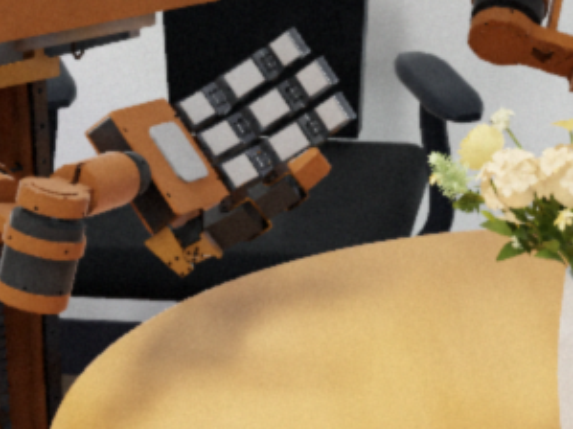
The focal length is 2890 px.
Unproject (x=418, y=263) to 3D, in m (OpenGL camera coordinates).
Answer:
(0.137, -0.051, -2.999)

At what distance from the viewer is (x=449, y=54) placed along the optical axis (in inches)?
168.39

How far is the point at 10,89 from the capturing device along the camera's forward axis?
3.11 metres

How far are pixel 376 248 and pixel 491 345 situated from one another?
27.9 cm

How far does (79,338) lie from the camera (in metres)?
4.53

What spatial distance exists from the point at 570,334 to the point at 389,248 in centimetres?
59.0

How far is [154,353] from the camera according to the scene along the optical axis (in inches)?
110.12

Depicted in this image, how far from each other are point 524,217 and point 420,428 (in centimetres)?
26.7

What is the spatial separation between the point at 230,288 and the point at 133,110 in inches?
12.08

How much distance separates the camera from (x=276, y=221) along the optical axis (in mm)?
3838

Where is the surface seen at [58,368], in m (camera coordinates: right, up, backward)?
(-0.253, -0.171, -3.204)

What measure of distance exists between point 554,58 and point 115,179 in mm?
718

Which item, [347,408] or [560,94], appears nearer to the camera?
[347,408]

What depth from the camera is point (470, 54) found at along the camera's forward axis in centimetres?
427.2

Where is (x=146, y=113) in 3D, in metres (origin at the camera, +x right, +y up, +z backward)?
(-0.132, 0.095, -2.726)

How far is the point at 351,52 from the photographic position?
4.05m

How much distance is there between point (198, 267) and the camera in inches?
146.69

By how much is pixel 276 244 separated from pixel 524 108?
26.42 inches

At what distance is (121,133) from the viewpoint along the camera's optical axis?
2.67 m
